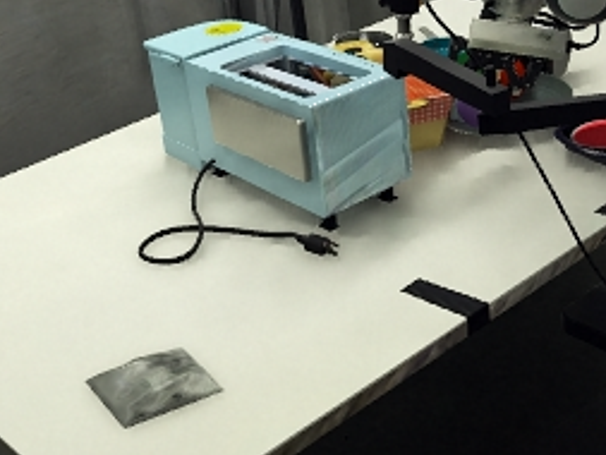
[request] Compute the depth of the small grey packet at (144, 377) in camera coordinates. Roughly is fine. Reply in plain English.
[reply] I'd estimate 1.3 m.
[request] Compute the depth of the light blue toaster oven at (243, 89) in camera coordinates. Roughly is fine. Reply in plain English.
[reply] I'd estimate 1.6 m.
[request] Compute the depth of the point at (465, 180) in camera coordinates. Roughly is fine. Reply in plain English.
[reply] I'd estimate 1.7 m.
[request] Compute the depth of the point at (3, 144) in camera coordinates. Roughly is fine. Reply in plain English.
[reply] I'd estimate 2.3 m.
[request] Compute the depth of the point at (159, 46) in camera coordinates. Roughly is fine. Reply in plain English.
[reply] I'd estimate 1.8 m.
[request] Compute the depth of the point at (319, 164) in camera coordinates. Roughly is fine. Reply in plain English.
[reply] I'd estimate 1.5 m.
